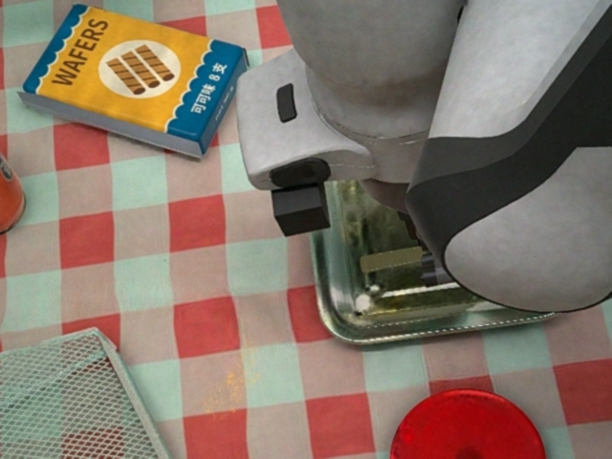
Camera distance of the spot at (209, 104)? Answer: 81.0 cm
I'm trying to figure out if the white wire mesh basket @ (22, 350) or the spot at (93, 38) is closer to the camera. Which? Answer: the white wire mesh basket @ (22, 350)
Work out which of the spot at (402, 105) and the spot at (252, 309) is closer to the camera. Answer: the spot at (402, 105)
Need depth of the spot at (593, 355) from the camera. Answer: 72.8 cm
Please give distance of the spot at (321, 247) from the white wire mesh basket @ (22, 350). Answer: 20.9 cm
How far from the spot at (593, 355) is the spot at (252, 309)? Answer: 22.9 cm
